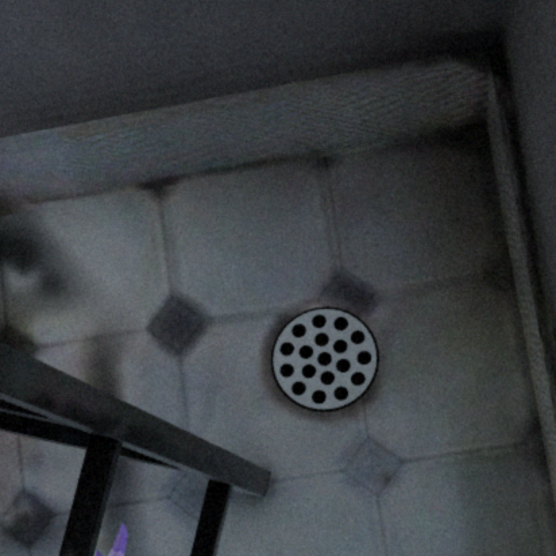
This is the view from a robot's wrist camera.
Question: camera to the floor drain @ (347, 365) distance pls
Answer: 1.21 meters

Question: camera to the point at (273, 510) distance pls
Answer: 1.18 meters

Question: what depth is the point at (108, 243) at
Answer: 1.26 meters

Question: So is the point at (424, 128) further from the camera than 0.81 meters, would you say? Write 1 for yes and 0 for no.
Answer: 1

